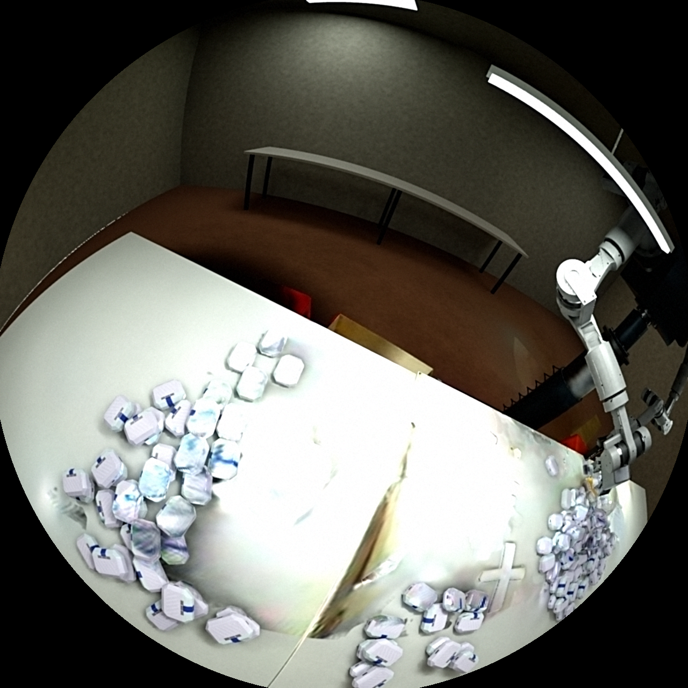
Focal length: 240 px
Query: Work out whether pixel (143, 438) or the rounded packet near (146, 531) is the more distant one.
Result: Pixel (143, 438).
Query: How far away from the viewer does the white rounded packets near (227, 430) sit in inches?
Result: About 12.3 inches.
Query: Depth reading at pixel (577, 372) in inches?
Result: About 21.3 inches.
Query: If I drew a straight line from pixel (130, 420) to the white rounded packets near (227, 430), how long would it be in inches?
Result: About 6.3 inches.
